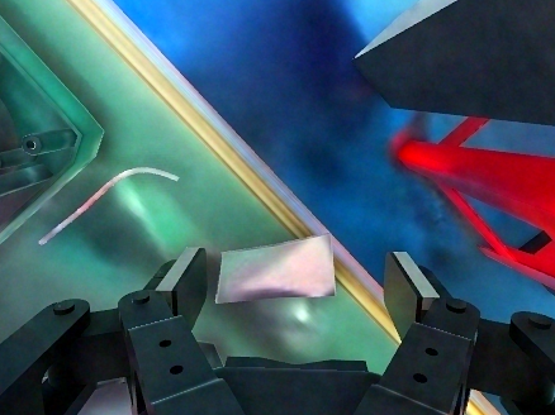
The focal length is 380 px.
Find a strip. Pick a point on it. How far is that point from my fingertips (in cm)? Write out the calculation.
Where the fingertips would meet: at (295, 273), depth: about 15.2 cm
Strip: at (292, 278), depth: about 15.1 cm
Forward = object depth - fingertip depth = 15.1 - 15.2 = -0.1 cm
Right of the fingertips: about -0.1 cm
Down from the fingertips: about 0.3 cm
Distance = sqrt(forward^2 + right^2 + down^2) = sqrt((-0.1)^2 + (-0.1)^2 + 0.3^2) = 0.3 cm
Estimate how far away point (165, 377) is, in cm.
7.0
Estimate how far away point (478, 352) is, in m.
0.10
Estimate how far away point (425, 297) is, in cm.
11.1
